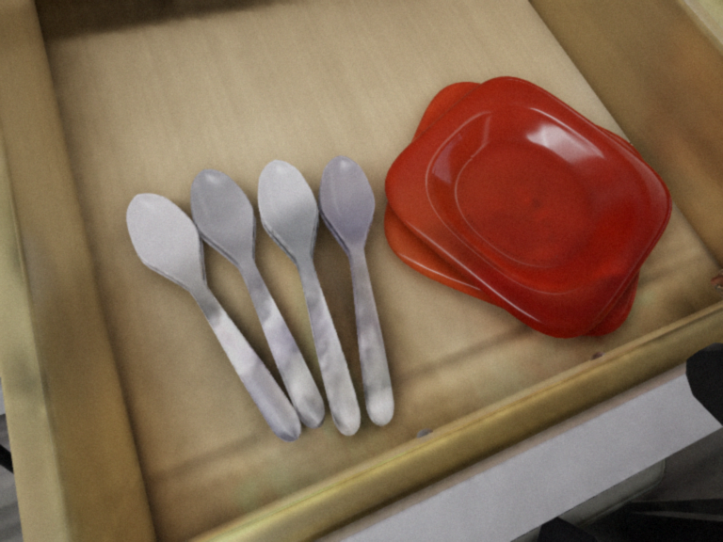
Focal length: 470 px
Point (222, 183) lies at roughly ten inches from the camera.
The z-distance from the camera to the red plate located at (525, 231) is eleven inches.
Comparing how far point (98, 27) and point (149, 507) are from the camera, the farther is point (98, 27).
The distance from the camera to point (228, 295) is ten inches.
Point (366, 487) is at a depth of six inches.
